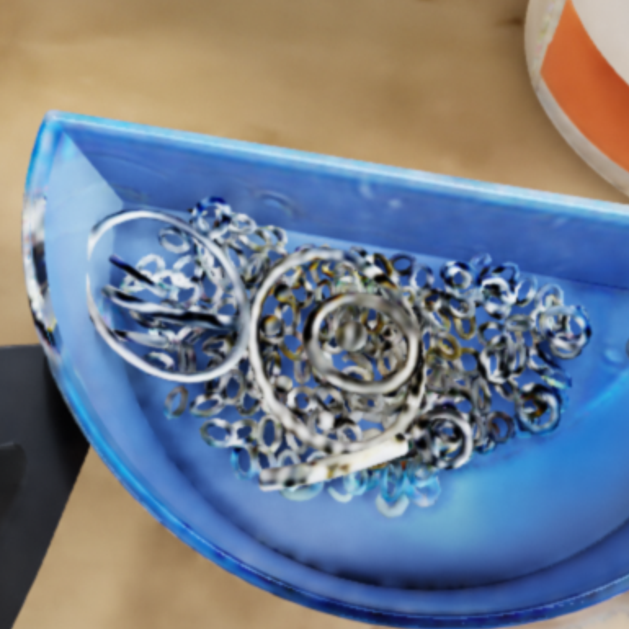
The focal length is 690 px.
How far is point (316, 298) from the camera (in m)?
0.101
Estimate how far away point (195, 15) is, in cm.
16.9
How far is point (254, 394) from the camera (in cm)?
9.5
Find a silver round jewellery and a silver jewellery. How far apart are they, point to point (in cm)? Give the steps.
Silver round jewellery: pixel (193, 319), depth ≈ 9.4 cm
Silver jewellery: pixel (397, 314), depth ≈ 9.3 cm
Gap in the image plane ≈ 2.8 cm
Depth gap = 9.4 - 9.3 = 0.1 cm
Straight-line distance = sqrt(gap in the image plane^2 + depth gap^2) = sqrt(2.8^2 + 0.1^2) = 2.8 cm
